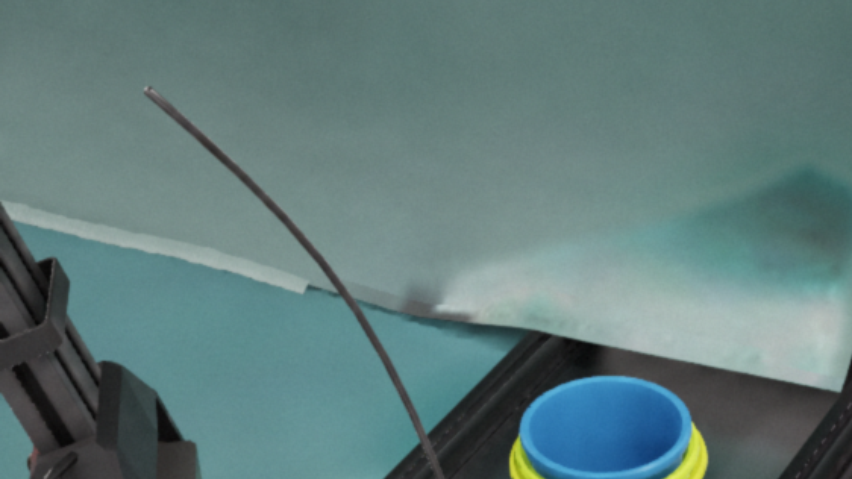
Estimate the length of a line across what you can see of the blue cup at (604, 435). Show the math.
Actual span ≈ 7.2 cm
Edge pixels: (520, 435), (690, 435)
Apparent span = 690 - 520 = 170 px
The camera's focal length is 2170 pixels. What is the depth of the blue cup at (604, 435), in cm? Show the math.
Distance = focal length * actual span / apparent span = 2170 * 7.2 / 170 = 91.9 cm
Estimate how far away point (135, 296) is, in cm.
118.3
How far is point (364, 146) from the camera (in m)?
1.162
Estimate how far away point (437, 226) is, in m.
1.145
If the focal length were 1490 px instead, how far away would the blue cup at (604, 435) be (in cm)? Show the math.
Distance = focal length * actual span / apparent span = 1490 * 7.2 / 170 = 63.1 cm
